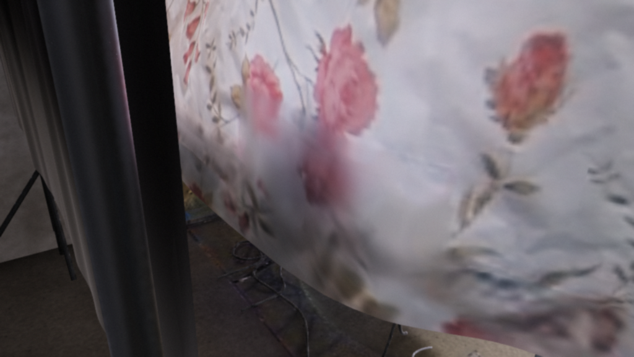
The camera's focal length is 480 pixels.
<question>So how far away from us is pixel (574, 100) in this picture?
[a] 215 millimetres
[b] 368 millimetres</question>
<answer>[a] 215 millimetres</answer>
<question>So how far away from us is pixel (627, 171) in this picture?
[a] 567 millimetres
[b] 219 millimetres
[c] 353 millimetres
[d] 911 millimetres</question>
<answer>[b] 219 millimetres</answer>
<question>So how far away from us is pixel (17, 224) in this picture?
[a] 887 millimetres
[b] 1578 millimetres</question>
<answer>[b] 1578 millimetres</answer>
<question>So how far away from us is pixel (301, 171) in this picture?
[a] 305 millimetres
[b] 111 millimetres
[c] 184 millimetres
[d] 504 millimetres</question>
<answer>[a] 305 millimetres</answer>
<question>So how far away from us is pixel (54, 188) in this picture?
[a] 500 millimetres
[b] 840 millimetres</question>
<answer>[b] 840 millimetres</answer>
